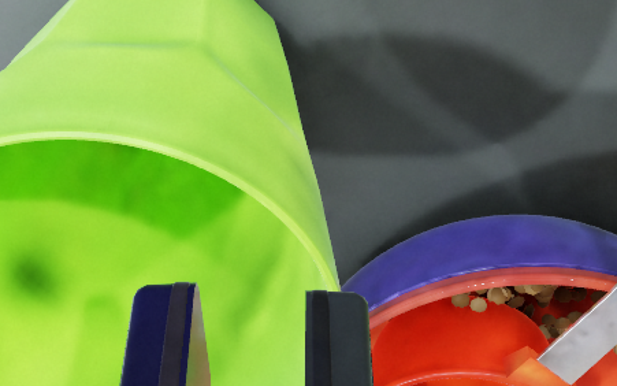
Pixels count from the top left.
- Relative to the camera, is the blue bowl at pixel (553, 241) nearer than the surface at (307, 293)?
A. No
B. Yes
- A
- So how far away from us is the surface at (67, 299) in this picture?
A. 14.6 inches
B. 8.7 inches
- B
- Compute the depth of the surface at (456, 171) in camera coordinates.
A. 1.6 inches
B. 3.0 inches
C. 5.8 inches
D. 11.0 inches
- D
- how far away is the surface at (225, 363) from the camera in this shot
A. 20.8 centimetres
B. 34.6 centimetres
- A
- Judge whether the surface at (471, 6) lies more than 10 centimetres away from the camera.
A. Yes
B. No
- A
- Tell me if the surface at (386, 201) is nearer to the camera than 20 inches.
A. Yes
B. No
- A
